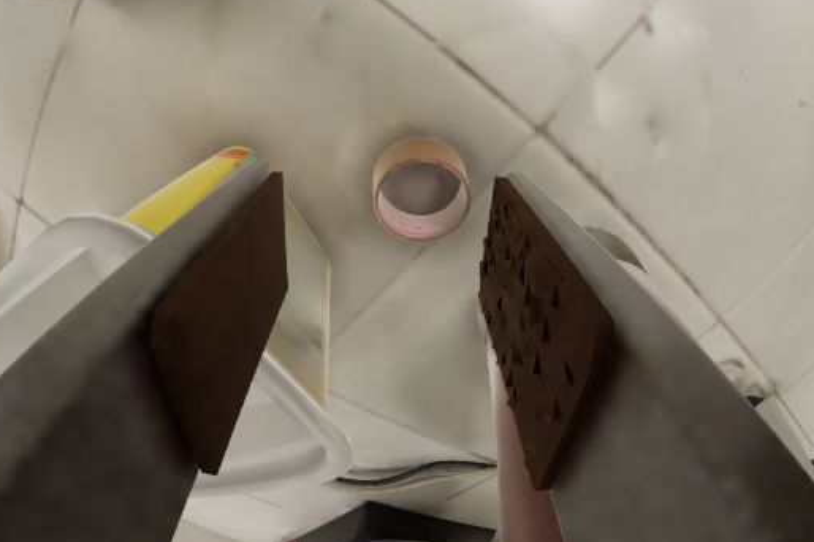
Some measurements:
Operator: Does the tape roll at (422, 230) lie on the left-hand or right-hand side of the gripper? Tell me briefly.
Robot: Confirmed: right.
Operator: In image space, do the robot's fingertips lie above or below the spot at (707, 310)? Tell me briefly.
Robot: The robot's fingertips appear above the spot at (707, 310) in the picture.
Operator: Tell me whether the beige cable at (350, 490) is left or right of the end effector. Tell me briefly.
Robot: Left, as far as I can tell.
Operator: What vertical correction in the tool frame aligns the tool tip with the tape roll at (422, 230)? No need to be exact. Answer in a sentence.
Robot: Move the gripper 1 inch down.
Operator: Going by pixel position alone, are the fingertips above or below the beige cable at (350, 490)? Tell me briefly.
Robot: The fingertips appear above the beige cable at (350, 490) in the image.
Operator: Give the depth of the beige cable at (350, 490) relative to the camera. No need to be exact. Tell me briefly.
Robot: Close to 9 inches.
